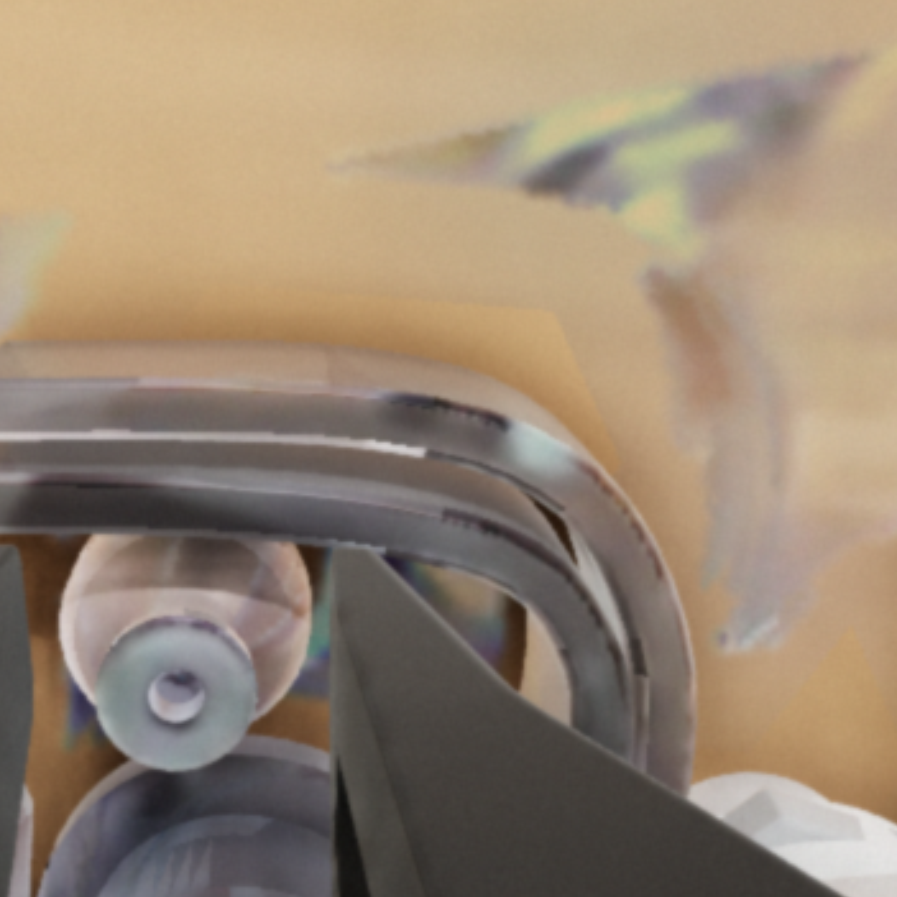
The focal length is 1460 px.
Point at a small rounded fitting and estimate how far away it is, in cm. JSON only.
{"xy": [144, 660], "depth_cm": 10.9}
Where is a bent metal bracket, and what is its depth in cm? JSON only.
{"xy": [162, 394], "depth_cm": 10.7}
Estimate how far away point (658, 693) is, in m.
0.111
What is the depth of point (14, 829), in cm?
10.0
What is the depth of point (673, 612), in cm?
11.0
